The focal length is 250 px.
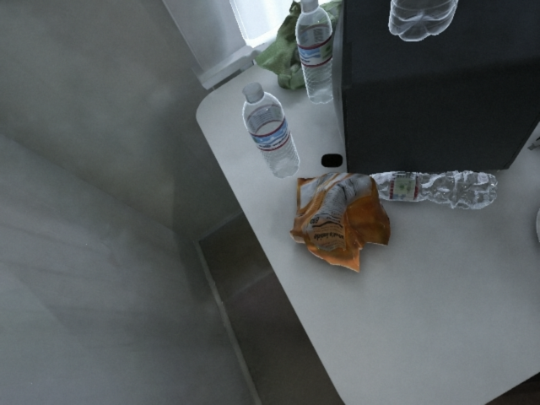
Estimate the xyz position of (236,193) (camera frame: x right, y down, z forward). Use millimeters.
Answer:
(-69, -18, 514)

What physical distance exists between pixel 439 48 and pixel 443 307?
0.315 m

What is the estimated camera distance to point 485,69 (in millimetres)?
238

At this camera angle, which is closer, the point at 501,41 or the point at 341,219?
the point at 501,41

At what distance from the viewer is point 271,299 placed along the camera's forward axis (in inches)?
44.35

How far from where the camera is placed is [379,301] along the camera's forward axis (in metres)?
0.353

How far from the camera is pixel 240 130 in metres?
0.595

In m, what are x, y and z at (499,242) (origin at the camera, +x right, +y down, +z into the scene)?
(0.318, 0.055, 0.341)

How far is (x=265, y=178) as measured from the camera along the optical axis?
0.509 m

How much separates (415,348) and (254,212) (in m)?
0.320

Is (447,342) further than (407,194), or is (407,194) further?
(407,194)

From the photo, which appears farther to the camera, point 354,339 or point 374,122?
point 354,339

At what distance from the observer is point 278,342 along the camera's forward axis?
3.411ft

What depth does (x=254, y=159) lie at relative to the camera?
541 mm

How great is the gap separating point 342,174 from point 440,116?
0.469ft

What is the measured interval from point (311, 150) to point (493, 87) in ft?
0.957

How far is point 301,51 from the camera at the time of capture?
1.496 feet
